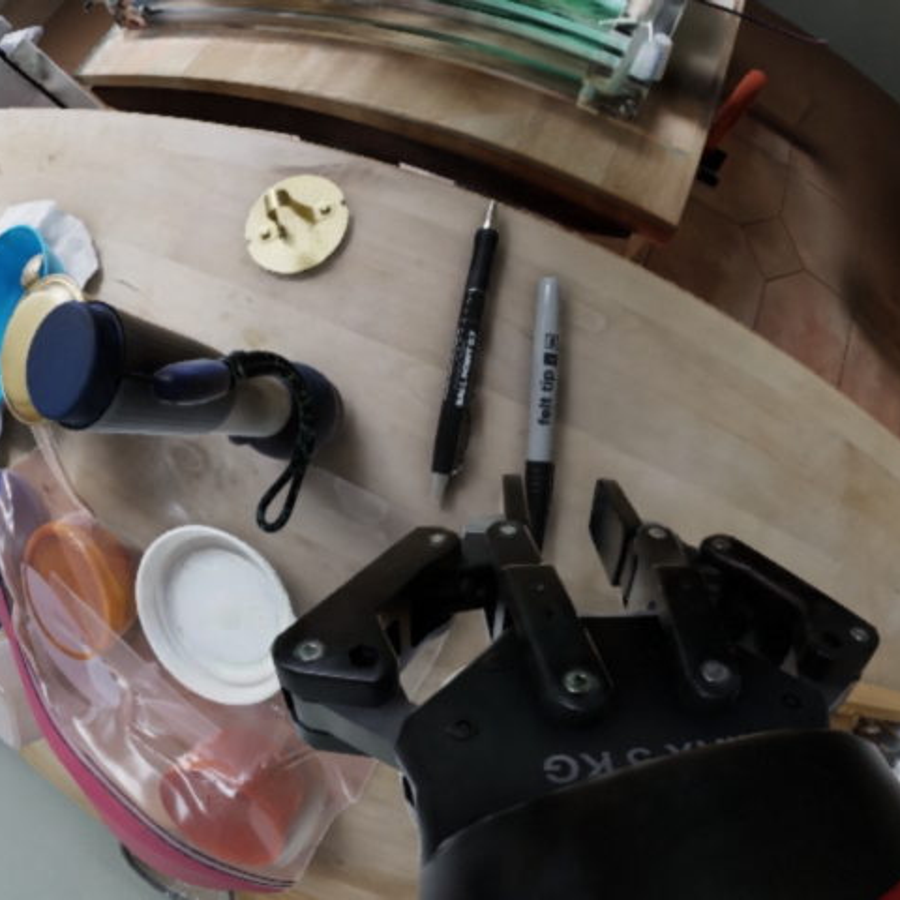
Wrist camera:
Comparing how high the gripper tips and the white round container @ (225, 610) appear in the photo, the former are higher.
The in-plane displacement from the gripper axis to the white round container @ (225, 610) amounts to 6.2 inches left and 3.0 inches down.
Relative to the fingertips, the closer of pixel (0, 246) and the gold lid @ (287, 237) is the gold lid @ (287, 237).
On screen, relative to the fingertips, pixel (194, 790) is lower.
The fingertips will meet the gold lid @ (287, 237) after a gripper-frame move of 4.9 inches left, 4.1 inches up and 3.3 inches forward.
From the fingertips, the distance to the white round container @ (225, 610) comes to 6.9 inches.
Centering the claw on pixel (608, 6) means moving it 2.6 inches right and 11.6 inches up.
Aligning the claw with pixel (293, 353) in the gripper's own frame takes 4.7 inches left and 1.8 inches up.
